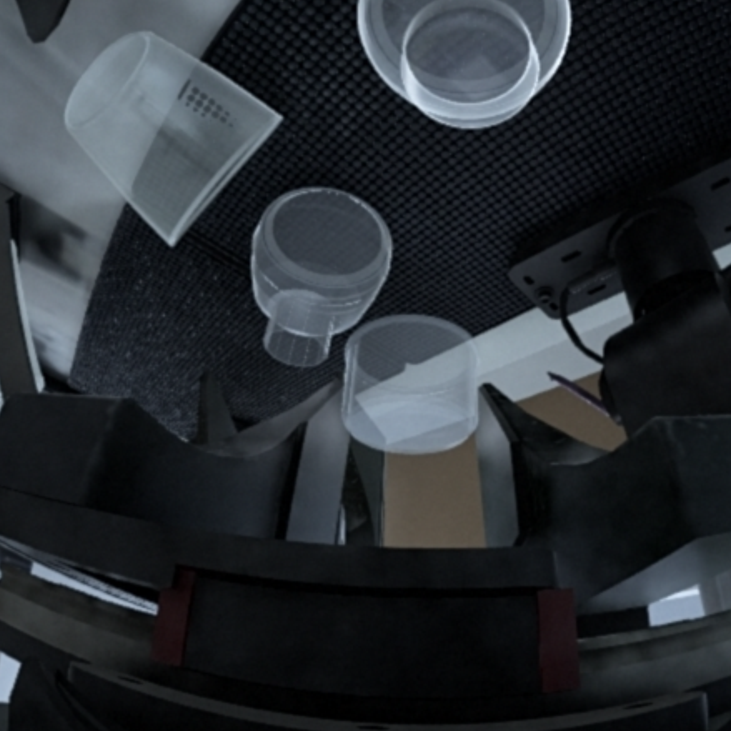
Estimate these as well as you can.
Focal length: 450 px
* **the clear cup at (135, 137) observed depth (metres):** 0.167
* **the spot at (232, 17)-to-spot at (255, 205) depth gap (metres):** 0.112
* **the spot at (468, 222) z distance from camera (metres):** 0.279
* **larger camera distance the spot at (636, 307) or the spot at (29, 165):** spot at (29, 165)
